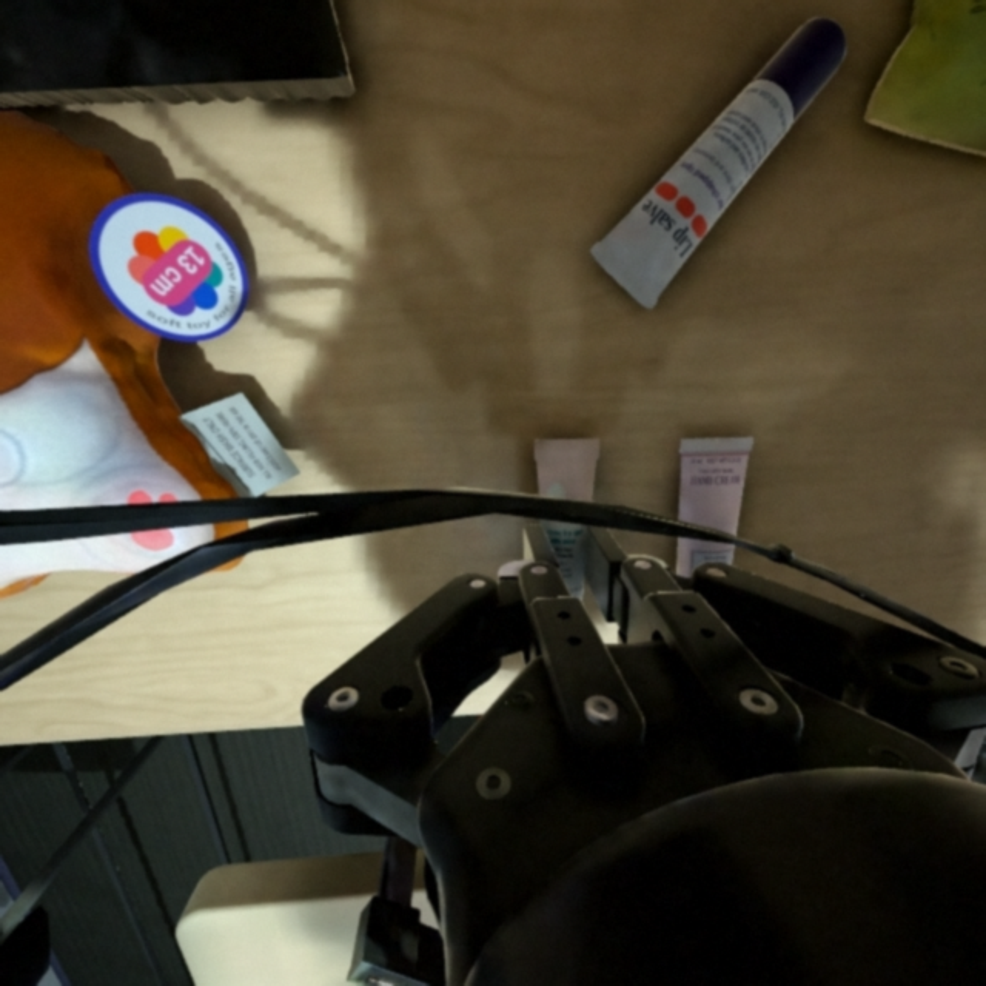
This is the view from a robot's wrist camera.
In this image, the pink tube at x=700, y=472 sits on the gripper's right.
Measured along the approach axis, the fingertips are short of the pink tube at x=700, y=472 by 5 mm.
